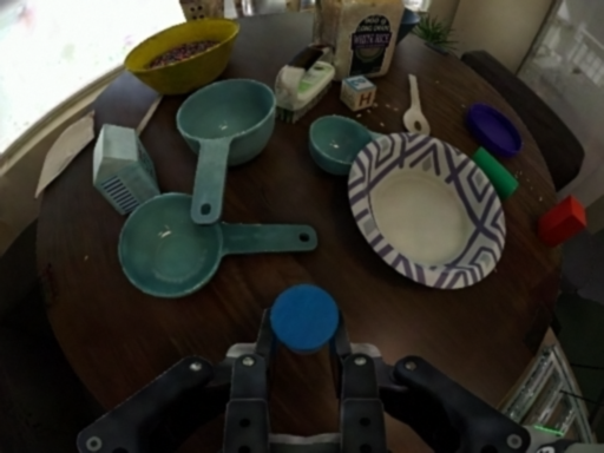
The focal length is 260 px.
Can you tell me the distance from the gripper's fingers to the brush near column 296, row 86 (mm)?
~216 mm.
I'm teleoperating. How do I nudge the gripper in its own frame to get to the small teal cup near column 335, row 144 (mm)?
Right: 33 mm / up: 99 mm / forward: 152 mm.
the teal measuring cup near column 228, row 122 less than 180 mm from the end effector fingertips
No.
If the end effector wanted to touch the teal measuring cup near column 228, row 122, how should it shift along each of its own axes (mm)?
Left: 82 mm / up: 127 mm / forward: 170 mm.
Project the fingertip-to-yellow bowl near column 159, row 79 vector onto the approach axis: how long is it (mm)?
~182 mm.
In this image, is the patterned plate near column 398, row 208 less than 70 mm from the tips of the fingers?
No.
